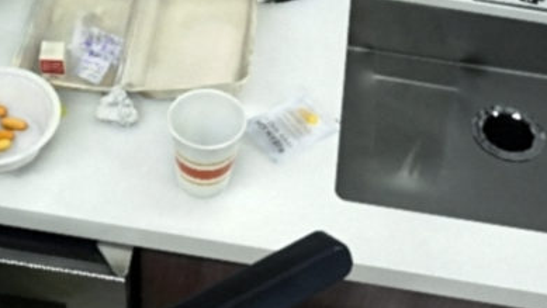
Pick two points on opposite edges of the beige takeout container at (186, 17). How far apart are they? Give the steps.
Physical size ≈ 31.0 cm
Edge pixels: (22, 30), (254, 32)
Size in the image = √((254 − 22)² + (32 − 30)²) = 232 px
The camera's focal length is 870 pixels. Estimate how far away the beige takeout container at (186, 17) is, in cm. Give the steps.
Depth = focal length × physical size / size in the image = 870 × 31.0 / 232 = 116.2 cm
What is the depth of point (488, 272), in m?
1.02
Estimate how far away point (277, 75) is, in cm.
119.3
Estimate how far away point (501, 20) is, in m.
1.35
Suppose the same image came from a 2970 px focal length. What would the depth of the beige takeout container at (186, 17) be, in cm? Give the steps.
Depth = focal length × physical size / size in the image = 2970 × 31.0 / 232 = 396.9 cm
